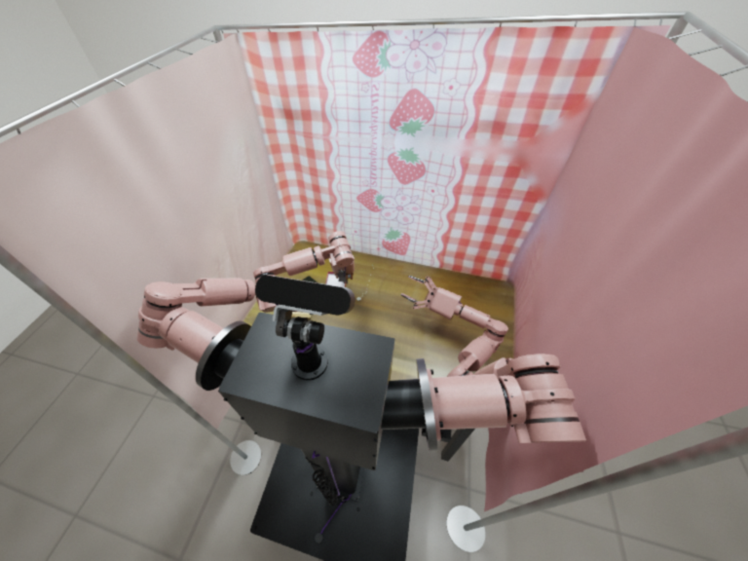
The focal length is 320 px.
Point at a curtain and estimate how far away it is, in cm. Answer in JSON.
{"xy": [498, 137], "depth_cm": 95.1}
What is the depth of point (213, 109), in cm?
94.7
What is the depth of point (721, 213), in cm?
42.5
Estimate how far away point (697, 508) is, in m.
1.371
